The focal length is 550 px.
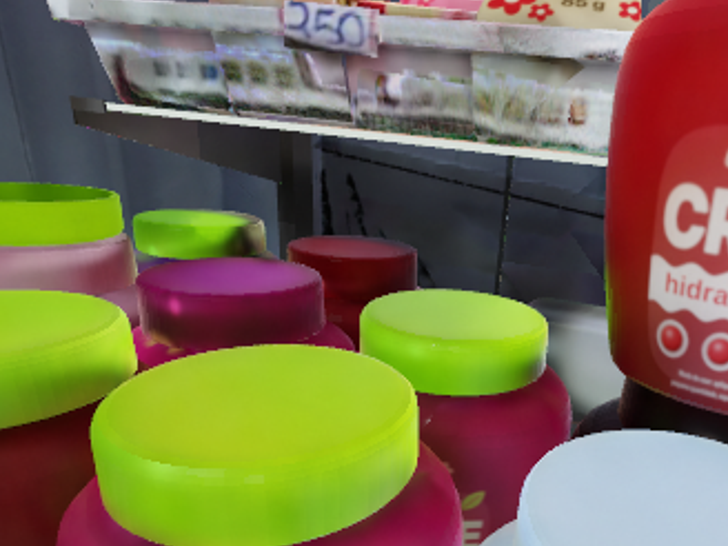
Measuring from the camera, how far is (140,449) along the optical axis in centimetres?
14.5

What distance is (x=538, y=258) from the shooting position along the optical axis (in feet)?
2.148

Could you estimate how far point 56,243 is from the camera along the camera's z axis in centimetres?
36.7

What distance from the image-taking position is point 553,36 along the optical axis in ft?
0.954

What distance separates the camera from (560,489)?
12.0cm

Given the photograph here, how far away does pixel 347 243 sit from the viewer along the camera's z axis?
42.4 centimetres

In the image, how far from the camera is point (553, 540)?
0.335 ft

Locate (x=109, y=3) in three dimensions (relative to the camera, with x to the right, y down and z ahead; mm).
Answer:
(-133, -149, 423)

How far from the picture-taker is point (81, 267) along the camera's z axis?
372 mm

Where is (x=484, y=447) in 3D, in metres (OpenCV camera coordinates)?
(0.051, 0.072, 0.212)

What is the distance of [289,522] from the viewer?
137 millimetres

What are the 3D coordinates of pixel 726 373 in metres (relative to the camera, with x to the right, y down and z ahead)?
(0.113, 0.031, 0.145)

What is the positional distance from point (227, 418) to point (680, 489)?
12.1 centimetres
